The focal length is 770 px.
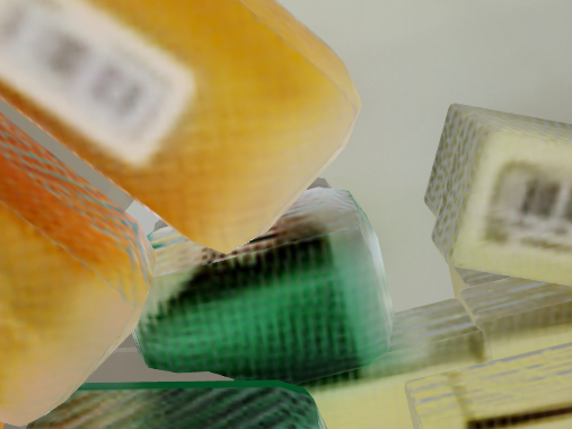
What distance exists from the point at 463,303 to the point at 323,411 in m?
0.027

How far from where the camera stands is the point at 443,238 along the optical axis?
11.4cm

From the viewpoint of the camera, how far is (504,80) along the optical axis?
0.126m

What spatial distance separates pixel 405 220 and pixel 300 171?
65 millimetres

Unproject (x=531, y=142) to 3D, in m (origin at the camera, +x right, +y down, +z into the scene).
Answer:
(0.033, -0.010, 0.105)

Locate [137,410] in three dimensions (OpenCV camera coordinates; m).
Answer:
(-0.017, 0.023, 0.090)

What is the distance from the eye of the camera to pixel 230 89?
0.067 metres

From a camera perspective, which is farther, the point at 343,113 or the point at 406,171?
the point at 406,171

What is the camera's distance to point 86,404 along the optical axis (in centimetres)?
9.1

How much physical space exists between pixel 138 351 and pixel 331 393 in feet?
0.096

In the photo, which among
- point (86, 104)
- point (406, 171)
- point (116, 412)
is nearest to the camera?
point (86, 104)

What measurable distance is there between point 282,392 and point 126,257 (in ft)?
0.095

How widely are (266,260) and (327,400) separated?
26 millimetres

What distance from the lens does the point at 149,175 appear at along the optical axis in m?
0.070

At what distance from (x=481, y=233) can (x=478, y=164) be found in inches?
0.40

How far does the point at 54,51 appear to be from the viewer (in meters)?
0.065

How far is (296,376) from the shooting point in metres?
0.111

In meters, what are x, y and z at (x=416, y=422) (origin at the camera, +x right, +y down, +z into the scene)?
(0.018, 0.029, 0.110)

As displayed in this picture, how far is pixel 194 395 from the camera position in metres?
0.093

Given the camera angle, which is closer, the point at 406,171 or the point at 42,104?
the point at 42,104

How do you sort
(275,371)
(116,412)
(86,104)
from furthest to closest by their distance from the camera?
(275,371), (116,412), (86,104)

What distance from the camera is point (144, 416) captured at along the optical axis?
0.089 meters

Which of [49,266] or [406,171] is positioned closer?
[49,266]
